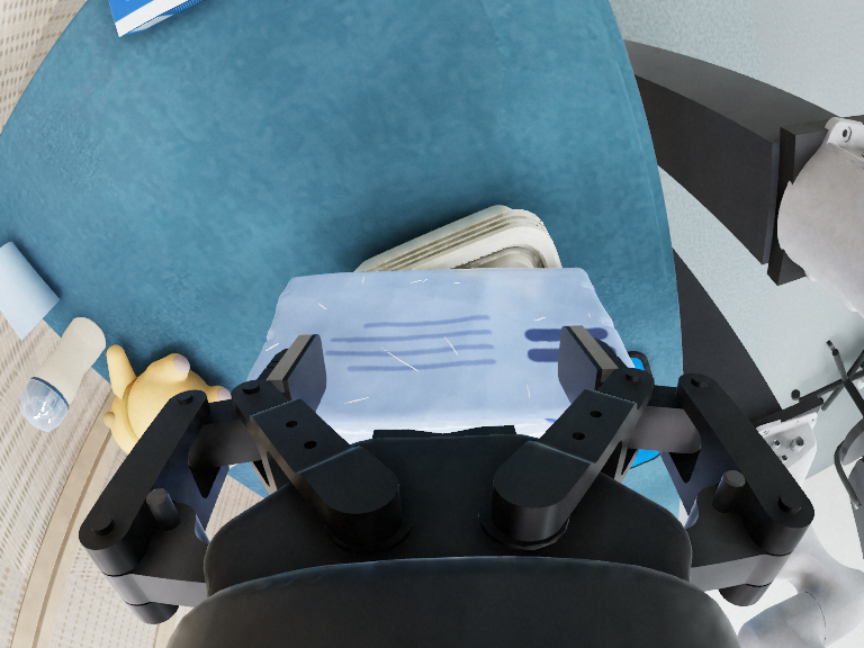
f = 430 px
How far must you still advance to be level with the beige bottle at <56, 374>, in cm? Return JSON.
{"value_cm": 14.7}
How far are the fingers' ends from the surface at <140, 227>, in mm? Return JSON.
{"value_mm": 339}
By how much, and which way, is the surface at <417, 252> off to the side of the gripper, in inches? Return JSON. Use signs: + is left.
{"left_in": 0.5}
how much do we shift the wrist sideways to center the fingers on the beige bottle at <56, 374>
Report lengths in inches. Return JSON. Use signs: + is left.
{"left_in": 16.1}
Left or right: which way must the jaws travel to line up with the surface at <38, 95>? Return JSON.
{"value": "left"}
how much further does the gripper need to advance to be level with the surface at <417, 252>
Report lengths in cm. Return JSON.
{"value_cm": 14.2}
